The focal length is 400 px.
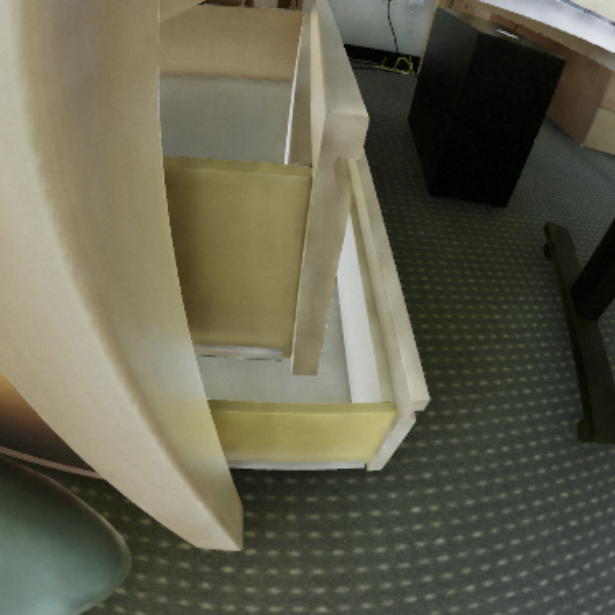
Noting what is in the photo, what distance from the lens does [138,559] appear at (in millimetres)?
421

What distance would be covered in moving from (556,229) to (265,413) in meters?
0.854

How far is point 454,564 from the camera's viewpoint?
1.449ft

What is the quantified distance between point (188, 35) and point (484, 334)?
78.8 cm

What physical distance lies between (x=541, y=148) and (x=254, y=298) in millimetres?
1664

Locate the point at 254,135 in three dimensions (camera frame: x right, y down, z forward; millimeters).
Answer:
(-77, -224, 497)

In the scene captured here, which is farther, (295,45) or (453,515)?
(295,45)

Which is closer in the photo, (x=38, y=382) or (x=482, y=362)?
(x=38, y=382)

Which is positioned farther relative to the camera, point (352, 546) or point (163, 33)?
point (163, 33)

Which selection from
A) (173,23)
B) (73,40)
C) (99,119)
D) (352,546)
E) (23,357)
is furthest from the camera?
(173,23)

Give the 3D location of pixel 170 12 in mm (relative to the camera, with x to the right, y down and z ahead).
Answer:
(-126, -232, 255)

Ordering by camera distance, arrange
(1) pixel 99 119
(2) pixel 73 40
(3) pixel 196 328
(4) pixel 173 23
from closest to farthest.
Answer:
(2) pixel 73 40
(1) pixel 99 119
(3) pixel 196 328
(4) pixel 173 23

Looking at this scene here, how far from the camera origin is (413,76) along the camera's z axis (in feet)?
6.024

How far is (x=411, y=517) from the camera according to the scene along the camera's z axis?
19.29 inches

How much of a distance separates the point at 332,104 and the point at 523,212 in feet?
3.523

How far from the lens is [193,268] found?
0.747 feet

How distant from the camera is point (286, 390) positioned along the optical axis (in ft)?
1.772

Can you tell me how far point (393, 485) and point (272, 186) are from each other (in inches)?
18.66

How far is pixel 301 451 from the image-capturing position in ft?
1.465

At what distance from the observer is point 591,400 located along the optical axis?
525 millimetres

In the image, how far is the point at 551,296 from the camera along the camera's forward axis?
793mm

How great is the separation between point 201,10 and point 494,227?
0.856 metres

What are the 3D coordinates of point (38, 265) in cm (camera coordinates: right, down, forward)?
(-6.3, -0.7, 7.9)
